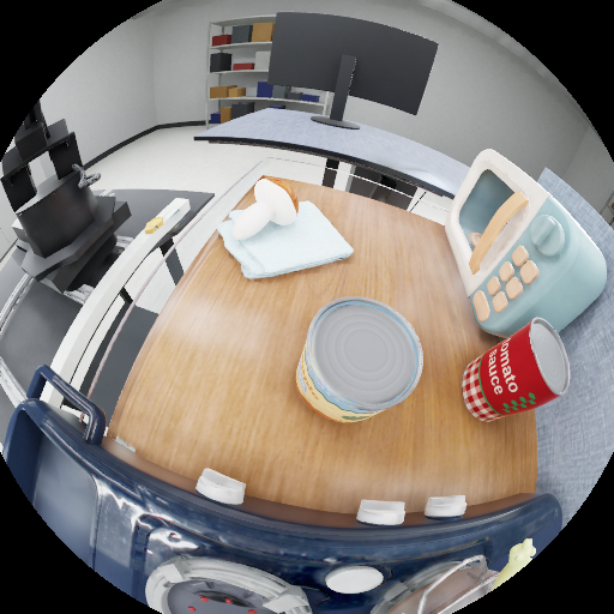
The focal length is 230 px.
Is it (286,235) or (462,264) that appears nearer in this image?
(286,235)

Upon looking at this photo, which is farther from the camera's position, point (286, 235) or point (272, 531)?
point (286, 235)

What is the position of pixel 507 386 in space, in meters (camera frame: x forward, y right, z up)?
(0.120, 0.147, -0.059)

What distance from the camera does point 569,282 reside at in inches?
4.26

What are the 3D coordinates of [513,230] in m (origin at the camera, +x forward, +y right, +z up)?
(0.165, 0.213, 0.078)

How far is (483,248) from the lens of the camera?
0.199m

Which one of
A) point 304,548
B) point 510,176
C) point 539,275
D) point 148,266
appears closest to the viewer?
point 304,548

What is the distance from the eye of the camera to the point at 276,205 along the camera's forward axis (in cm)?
21.1

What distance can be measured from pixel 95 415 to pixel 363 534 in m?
0.156

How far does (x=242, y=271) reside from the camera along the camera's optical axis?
20.7 centimetres

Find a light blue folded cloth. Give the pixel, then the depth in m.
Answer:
[311, 234], 0.241 m

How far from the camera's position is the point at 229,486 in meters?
0.092

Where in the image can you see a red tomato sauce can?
[536,374]

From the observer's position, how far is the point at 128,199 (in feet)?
1.100

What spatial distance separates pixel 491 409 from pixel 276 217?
271mm

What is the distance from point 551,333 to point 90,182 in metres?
0.445

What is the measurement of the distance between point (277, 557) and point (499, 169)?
39.1 cm

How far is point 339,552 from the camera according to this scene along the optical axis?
0.211 feet

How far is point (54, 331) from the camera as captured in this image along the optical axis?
17.1 centimetres
